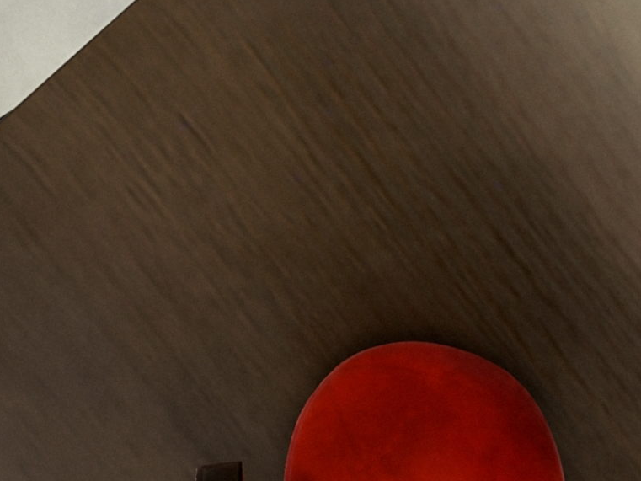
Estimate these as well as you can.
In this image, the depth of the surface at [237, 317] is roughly 19.3 cm.
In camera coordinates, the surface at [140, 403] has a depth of 19.7 cm.
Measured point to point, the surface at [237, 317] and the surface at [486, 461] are 6.2 cm apart.
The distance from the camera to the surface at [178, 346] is 19.4 cm.
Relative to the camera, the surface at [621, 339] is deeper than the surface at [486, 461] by 4.1 cm.
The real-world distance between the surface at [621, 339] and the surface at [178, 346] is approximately 8.9 cm.
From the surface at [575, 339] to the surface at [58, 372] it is 10.5 cm.
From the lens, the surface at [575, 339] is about 19.3 cm away.
